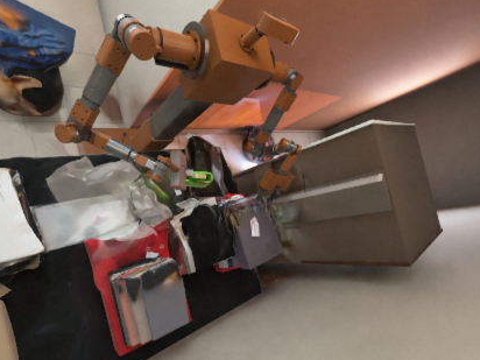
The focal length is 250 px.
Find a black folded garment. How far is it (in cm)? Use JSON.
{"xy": [197, 227], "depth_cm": 117.9}
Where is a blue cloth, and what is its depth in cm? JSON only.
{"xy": [30, 39], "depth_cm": 146.0}
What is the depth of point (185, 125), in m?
1.33
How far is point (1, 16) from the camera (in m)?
1.42
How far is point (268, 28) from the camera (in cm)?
73.4
